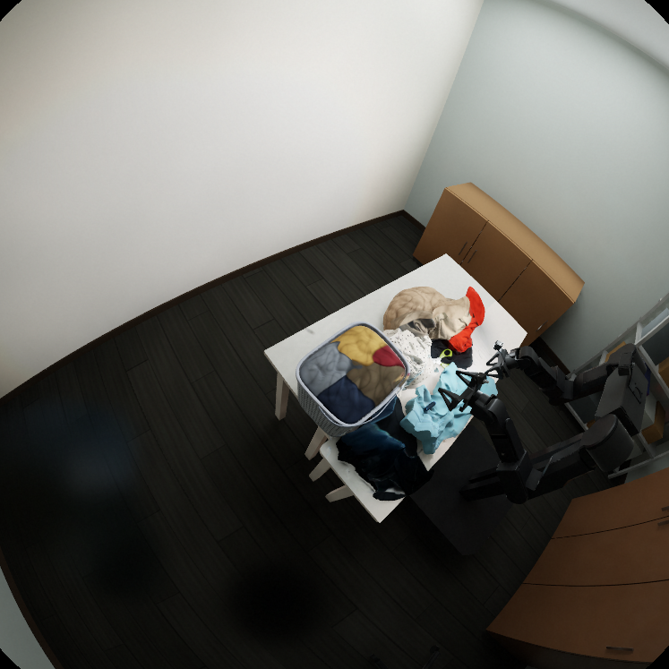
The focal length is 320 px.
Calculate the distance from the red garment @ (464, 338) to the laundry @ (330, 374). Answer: 0.7 metres
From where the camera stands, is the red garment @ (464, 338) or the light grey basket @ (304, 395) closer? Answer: the light grey basket
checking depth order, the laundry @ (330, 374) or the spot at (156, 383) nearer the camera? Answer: the laundry @ (330, 374)
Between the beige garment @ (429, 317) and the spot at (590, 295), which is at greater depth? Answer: the spot at (590, 295)
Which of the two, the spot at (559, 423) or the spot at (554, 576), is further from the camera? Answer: the spot at (559, 423)
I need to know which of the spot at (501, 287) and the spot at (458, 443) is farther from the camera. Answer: the spot at (501, 287)
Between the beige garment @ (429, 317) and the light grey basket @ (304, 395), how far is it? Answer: 0.6 metres
